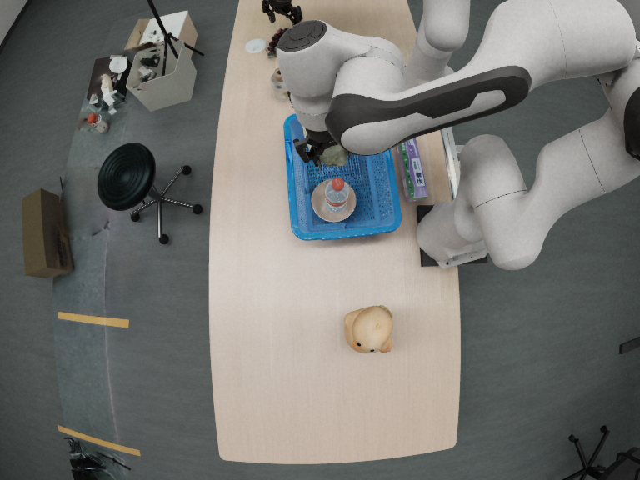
Which is the closer of the two, the plush duck at (365,337) or the point at (391,269)?

the plush duck at (365,337)

Is the gap between the camera and the bottle at (337,206) smaller than 100 centimeters?

yes

What is the depth value of the point at (371,202) in cm? Roughly is fine.

87 centimeters

If you stretched a string from the bottle at (337,206) straight to the plush duck at (365,337), how long would it be in cm? Roughly is fine.

33 centimeters

Find the depth of the stool at (117,189). (in cm) Roughly is fine.

119 centimeters

